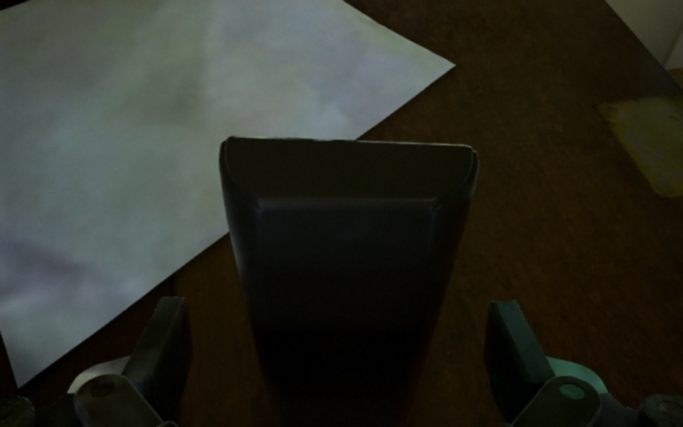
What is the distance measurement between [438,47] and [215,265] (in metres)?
0.226

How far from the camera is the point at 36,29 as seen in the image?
426 millimetres

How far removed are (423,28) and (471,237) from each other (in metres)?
0.188

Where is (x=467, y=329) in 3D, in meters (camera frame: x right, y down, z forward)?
(0.059, 0.054, 0.281)

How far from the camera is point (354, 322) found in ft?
0.468

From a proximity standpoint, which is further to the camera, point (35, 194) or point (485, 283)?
point (35, 194)

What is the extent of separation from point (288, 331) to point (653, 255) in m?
0.238

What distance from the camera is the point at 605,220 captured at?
0.323 meters

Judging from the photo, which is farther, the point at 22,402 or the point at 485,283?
the point at 485,283

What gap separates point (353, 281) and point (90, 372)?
0.223 feet

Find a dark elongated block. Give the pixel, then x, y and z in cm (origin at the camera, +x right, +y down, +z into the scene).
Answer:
(370, 219), at (0.6, 0.1, 11.9)

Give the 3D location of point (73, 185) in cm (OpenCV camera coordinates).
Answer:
(-14.8, -1.6, 33.2)

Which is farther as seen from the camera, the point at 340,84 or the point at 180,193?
the point at 340,84

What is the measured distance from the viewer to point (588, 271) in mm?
302

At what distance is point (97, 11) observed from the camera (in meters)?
0.438

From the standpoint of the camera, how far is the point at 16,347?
270 mm

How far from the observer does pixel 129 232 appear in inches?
12.22

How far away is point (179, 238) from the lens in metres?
0.308
